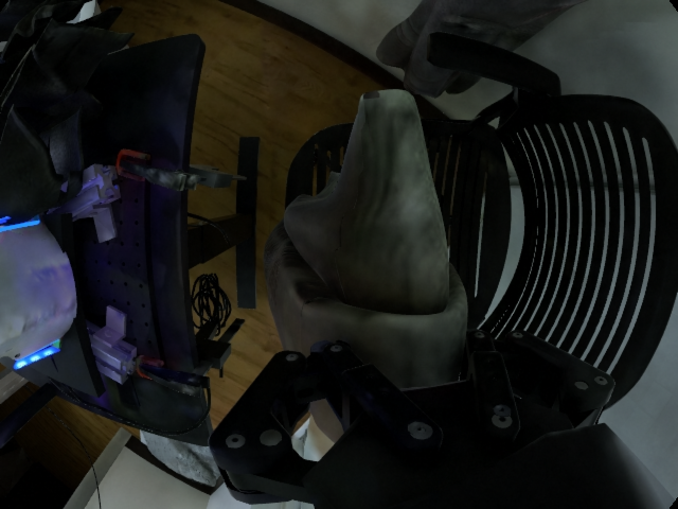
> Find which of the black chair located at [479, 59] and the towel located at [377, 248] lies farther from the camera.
the black chair
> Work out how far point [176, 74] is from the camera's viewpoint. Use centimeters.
It's 25.5 centimeters away.
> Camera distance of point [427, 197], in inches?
The camera is 4.8 inches from point [427, 197].
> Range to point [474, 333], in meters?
Estimated at 0.119 meters.
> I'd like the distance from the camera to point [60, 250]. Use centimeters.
Around 21.0 centimeters.
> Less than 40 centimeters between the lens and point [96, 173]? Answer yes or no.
Yes.
